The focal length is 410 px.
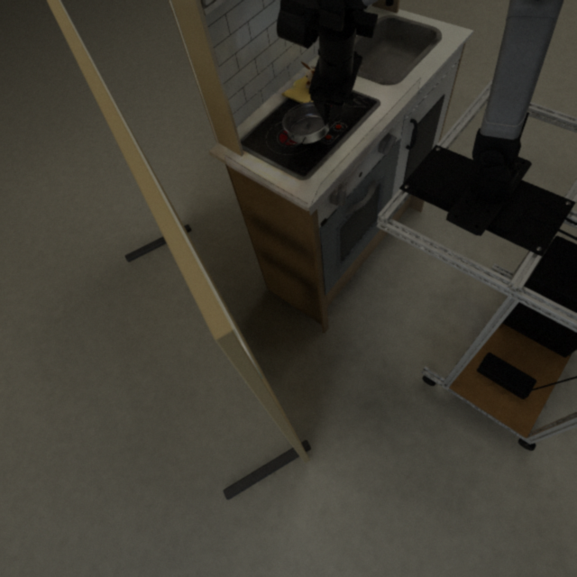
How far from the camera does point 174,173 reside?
1.849 m

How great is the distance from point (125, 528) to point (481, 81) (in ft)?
7.386

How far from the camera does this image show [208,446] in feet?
4.150

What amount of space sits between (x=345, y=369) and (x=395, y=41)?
0.950m

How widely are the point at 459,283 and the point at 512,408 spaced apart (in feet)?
1.500

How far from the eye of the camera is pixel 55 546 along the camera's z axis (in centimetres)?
118.1

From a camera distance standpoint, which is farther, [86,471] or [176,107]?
[176,107]

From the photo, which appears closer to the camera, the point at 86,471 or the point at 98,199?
the point at 86,471

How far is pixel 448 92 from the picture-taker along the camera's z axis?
111.9cm

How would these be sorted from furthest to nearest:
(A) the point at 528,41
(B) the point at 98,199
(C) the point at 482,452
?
(B) the point at 98,199 > (C) the point at 482,452 > (A) the point at 528,41

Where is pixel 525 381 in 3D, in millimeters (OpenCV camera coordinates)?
(648, 255, 1131)

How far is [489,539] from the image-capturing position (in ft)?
3.517

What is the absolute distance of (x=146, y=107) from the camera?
209.9cm

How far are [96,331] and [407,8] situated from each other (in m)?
2.283

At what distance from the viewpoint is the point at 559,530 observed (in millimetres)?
1064

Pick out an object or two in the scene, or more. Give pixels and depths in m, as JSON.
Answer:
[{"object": "toy oven door", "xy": [345, 227], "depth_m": 1.033}, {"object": "silver metal pot", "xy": [308, 127], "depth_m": 0.851}]

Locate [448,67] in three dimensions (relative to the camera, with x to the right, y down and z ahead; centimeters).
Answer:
(39.6, -54.7, 102.1)

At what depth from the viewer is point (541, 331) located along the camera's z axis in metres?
1.159
